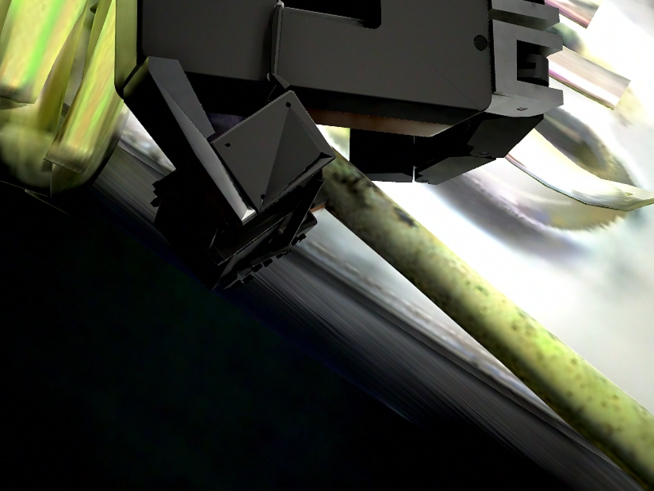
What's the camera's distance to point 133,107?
26.5 cm
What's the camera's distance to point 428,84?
29.3 cm
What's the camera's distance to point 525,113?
32.4 cm
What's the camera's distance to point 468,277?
38.4 cm
